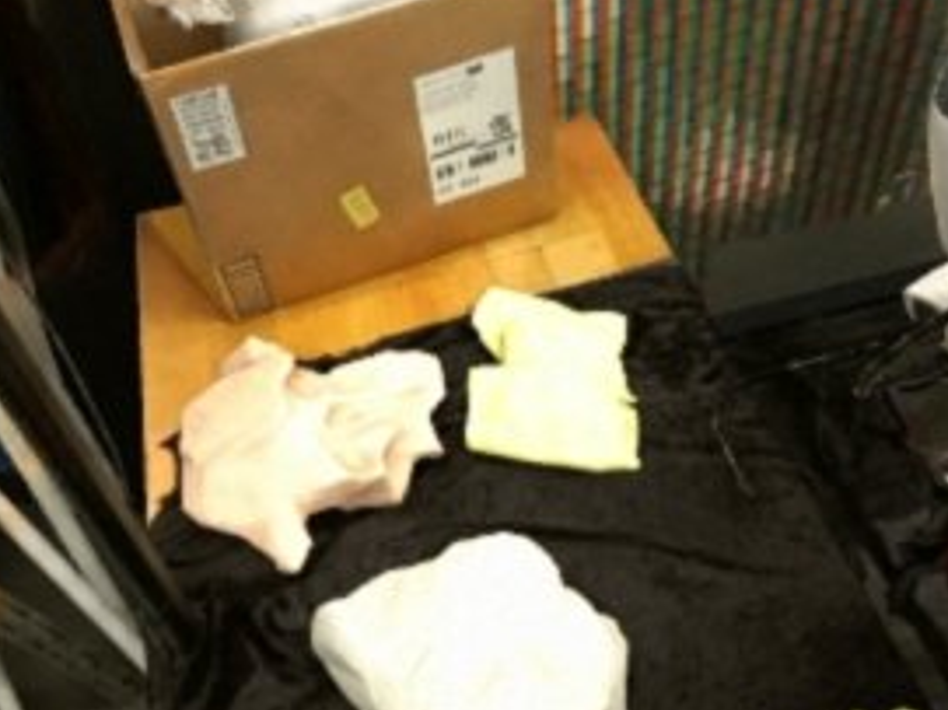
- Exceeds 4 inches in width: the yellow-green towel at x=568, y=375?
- yes
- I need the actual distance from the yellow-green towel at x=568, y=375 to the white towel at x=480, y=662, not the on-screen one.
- 12.1 inches
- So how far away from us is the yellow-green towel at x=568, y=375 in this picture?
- 37.2 inches
